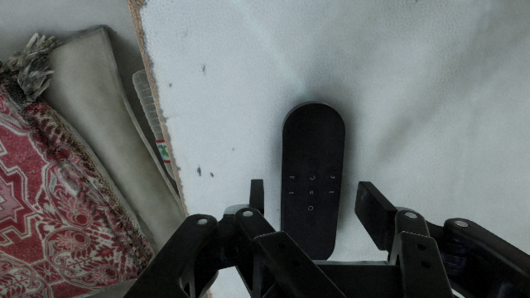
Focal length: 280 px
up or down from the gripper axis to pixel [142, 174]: down
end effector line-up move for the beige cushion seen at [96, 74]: 243mm left, 59mm up
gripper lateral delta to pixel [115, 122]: 225mm left
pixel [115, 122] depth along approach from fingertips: 227mm
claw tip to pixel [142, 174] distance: 312mm
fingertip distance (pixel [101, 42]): 358mm
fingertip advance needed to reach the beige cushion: 235mm
